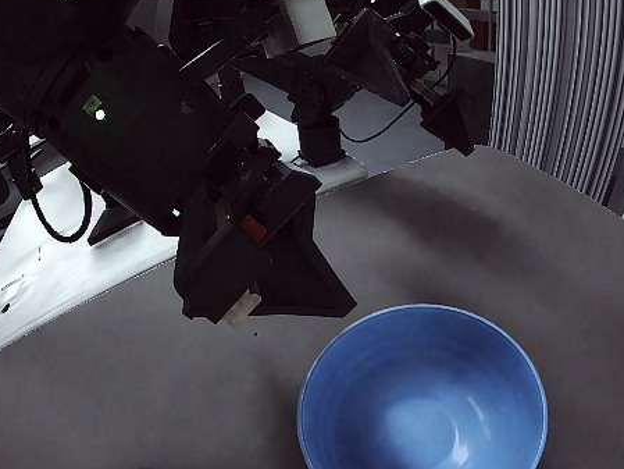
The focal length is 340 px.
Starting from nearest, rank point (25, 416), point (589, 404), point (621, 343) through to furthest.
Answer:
point (589, 404)
point (621, 343)
point (25, 416)

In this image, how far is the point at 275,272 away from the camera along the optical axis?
0.134 metres

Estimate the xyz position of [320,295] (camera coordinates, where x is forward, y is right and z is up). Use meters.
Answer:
(0.151, 0.004, -0.028)

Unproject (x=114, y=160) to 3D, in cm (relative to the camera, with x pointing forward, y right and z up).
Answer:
(9.7, -6.5, 2.6)

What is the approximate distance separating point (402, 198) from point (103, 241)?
0.411 meters

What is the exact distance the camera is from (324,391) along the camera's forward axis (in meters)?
0.183

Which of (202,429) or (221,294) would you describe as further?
(202,429)

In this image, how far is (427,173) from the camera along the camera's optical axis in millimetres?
441

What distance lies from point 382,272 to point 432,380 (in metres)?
0.122

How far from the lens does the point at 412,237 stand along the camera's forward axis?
338 millimetres

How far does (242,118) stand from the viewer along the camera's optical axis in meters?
0.106

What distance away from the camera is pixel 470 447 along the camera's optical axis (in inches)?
6.33

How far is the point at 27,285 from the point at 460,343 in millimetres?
553

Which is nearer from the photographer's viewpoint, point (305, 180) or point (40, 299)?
point (305, 180)

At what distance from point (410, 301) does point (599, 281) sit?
20.5 centimetres

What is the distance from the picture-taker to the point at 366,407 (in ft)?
0.645

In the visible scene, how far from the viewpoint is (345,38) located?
23.8cm
